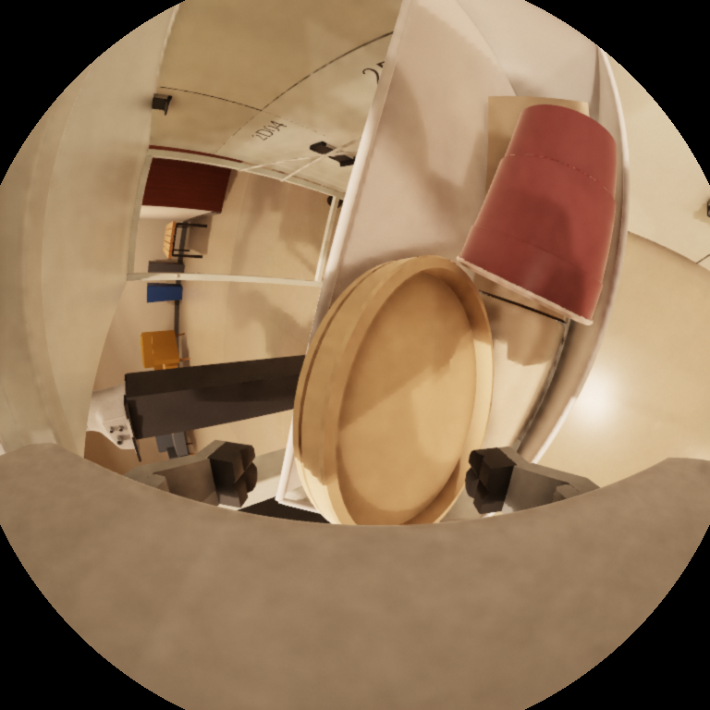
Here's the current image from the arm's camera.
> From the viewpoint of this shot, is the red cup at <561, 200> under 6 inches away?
yep
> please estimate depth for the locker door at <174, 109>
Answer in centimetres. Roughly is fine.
28 centimetres
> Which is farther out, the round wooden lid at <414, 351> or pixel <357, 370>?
the round wooden lid at <414, 351>
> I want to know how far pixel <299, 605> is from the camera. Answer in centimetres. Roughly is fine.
2 centimetres
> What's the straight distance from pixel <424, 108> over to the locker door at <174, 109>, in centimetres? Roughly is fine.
55 centimetres
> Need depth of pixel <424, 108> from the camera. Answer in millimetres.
95 millimetres
